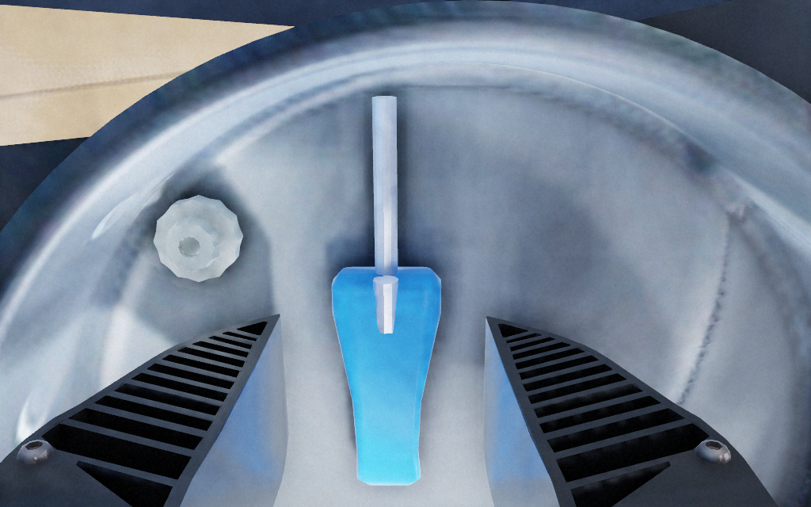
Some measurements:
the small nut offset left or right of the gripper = left 3.4 cm
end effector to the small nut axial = 0.7 cm
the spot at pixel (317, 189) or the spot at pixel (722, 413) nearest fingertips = the spot at pixel (317, 189)
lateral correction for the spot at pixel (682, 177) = right
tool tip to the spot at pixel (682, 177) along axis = 1.4 cm
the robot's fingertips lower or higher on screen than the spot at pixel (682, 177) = lower
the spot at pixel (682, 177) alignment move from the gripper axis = right 5.2 cm / up 3.3 cm
